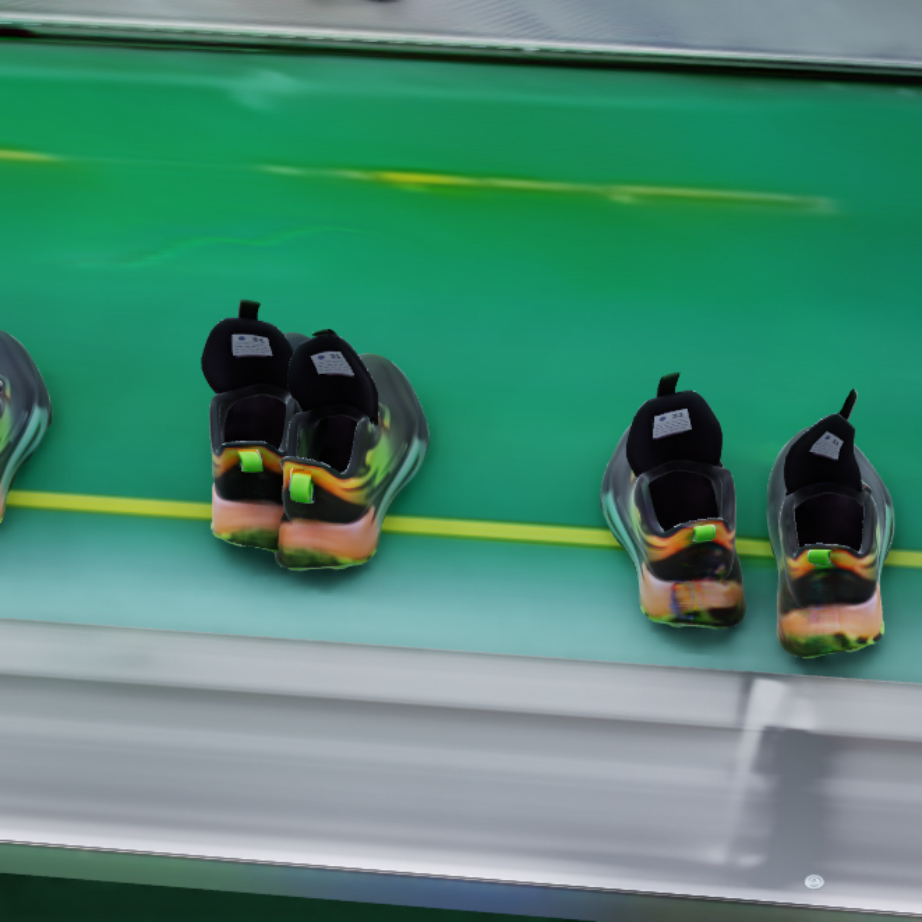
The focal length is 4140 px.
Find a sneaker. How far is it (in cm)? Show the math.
Pixel: (656, 486)
Endpoints: (657, 387), (679, 627)
Apparent size = √((679 - 657)² + (627 - 387)²) = 241 px
Real size ≈ 18.9 cm
Distance from the camera = focal length · real size / apparent size = 4140 · 18.9 / 241 = 324.7 cm
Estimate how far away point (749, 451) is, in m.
3.438
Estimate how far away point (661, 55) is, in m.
3.845
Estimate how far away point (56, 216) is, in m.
3.723
